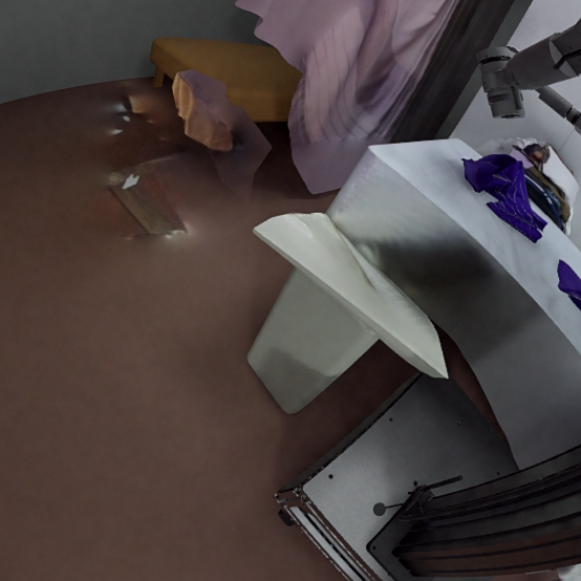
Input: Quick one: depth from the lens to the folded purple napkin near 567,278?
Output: approximately 696 millimeters
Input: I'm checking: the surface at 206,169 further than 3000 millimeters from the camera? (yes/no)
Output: no
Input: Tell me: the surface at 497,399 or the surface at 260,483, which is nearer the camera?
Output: the surface at 497,399
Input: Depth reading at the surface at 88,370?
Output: approximately 900 millimeters
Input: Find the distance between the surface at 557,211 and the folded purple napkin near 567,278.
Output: approximately 618 millimeters
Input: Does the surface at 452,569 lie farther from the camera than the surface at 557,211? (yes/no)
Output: no
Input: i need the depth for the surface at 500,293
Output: approximately 604 millimeters
